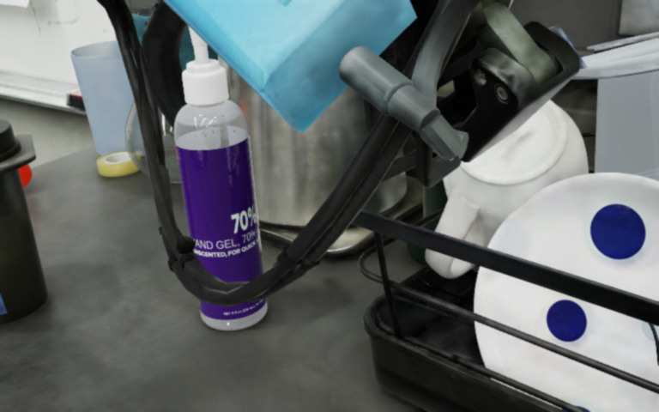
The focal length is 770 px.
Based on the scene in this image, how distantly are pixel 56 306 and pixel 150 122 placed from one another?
12.09 inches

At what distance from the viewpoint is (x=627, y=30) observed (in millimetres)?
572

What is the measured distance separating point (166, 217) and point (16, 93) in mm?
1196

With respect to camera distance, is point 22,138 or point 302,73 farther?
point 22,138

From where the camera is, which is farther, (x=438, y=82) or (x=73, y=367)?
(x=73, y=367)

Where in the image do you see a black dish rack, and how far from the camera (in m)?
(447, 355), 0.405 m

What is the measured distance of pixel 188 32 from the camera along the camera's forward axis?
0.736 meters

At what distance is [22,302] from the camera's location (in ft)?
1.819

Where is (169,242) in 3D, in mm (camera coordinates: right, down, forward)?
(-53, 12, 252)

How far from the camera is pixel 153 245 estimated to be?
656 millimetres

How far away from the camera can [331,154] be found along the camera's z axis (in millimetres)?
601

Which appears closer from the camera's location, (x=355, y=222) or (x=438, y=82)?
(x=438, y=82)

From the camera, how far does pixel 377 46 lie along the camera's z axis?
157 millimetres

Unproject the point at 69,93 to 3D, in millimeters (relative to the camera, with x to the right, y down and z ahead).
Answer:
(-412, -179, 1213)

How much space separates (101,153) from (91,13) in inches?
16.26

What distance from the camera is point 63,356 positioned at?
1.668ft

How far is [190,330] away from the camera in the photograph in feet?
1.732

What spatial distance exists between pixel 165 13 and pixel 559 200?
1.263 feet
